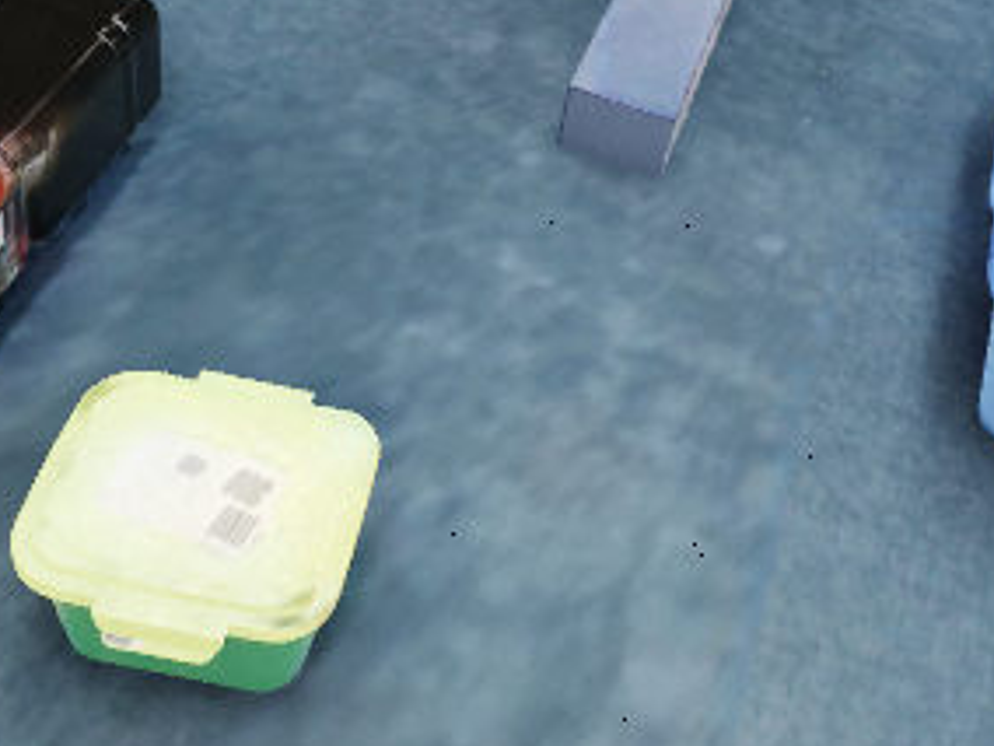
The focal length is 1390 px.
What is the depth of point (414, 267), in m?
0.578
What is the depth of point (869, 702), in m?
0.501
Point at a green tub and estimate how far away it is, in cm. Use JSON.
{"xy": [187, 523], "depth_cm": 40.5}
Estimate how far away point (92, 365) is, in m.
0.509
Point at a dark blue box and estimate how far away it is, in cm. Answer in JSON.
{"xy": [656, 82], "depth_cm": 63.4}
